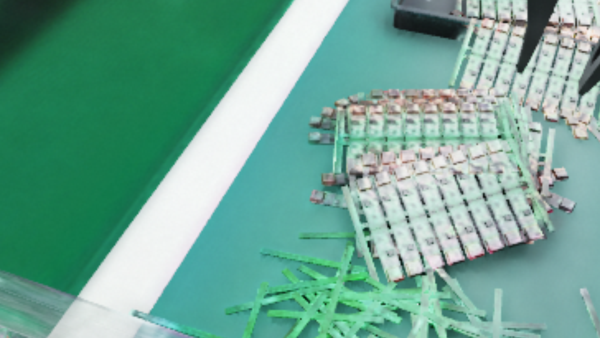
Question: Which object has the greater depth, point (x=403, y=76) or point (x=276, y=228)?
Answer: point (x=403, y=76)

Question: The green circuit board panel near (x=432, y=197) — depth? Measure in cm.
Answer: 43.6

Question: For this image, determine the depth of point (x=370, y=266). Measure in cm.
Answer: 42.1

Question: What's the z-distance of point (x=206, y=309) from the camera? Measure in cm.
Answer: 41.1

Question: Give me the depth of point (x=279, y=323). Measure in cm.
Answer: 40.4

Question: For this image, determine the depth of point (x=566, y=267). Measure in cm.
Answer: 42.4

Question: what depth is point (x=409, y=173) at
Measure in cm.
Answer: 44.2

